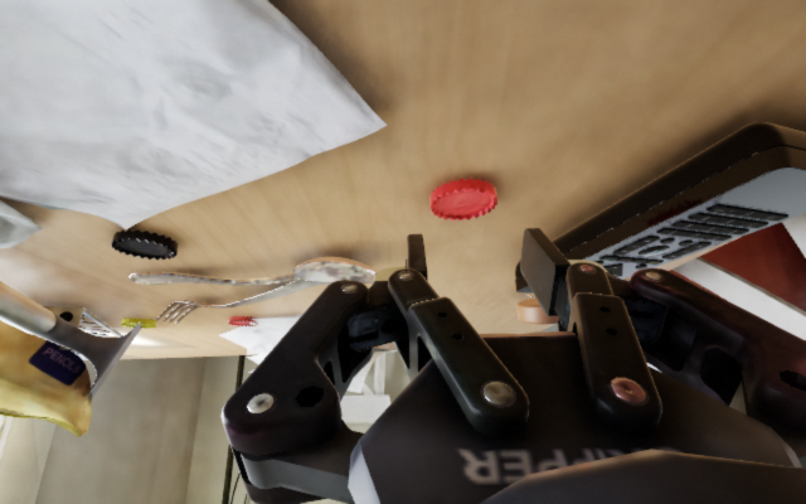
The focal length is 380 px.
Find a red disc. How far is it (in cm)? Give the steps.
Pixel: (443, 203)
Opposite edges: (429, 199), (497, 199)
Apparent span = 497 - 429 = 68 px
Physical span ~ 3.2 cm
Distance from the camera = focal length * physical span / apparent span = 380 * 3.2 / 68 = 17.9 cm
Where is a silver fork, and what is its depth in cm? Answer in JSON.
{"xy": [280, 291], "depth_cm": 31.4}
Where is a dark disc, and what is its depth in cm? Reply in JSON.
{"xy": [160, 246], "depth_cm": 22.0}
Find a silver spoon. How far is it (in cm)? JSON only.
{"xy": [324, 267], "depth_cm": 27.0}
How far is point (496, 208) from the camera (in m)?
0.202
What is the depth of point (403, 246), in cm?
24.7
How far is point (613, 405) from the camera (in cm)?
7.1
